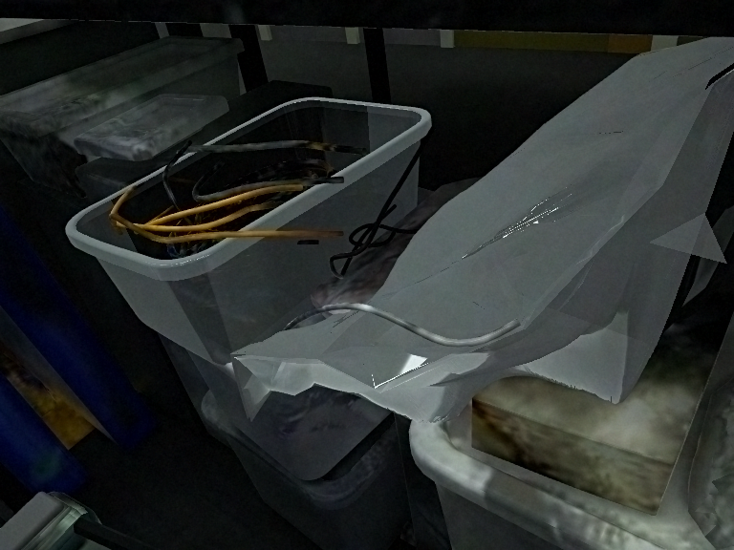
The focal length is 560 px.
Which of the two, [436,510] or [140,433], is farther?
[140,433]

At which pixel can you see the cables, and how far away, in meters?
(212,237), 0.495 meters

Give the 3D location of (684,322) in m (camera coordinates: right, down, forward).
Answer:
(0.249, 0.037, 0.440)

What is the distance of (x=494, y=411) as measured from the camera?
434 mm

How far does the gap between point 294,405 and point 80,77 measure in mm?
763

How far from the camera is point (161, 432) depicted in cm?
121.6

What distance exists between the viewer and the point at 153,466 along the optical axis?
1.15 metres

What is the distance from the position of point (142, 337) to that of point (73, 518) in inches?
41.53

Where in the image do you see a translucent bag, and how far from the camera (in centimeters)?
(638, 175), 19.5 centimeters

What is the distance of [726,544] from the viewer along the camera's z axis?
14.99 inches

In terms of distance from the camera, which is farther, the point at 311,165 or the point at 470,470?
the point at 311,165

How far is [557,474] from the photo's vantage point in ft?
1.44

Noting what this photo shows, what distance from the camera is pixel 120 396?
112.6cm

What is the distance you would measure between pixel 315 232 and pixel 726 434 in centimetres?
37.3

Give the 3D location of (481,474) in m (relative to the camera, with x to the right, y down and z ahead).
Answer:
(0.091, 0.158, 0.447)

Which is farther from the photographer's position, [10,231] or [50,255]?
[50,255]

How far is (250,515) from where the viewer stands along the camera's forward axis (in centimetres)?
102.6

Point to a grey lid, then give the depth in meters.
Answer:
(168, 117), 0.839 meters

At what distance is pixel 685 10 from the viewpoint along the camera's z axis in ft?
0.73

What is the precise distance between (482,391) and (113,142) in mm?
600
